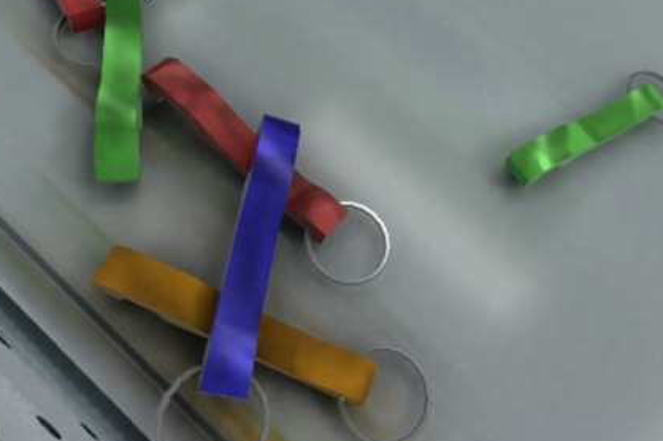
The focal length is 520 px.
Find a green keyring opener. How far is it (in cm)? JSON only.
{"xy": [124, 51], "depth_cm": 13.5}
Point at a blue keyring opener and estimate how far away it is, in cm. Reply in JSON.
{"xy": [246, 284], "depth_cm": 10.7}
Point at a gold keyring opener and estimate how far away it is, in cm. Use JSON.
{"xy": [348, 383], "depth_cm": 10.9}
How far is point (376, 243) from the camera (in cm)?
13.2
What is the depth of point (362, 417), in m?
0.113
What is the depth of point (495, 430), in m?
0.117
